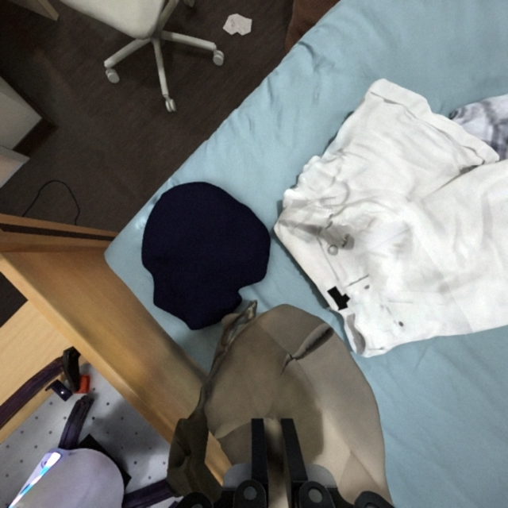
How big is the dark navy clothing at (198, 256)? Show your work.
Actual span ≈ 26.4 cm
Edge pixels: (162, 309), (237, 200)
Span in the image = √((237 - 162)² + (309 - 200)²) = 132 px
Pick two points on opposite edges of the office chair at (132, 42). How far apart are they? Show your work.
Actual span ≈ 48.0 cm
Edge pixels: (104, 66), (173, 9)
Span in the image = √((173 - 104)² + (66 - 9)²) = 89 px
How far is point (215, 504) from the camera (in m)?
0.081
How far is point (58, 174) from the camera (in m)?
1.288
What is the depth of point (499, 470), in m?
0.443
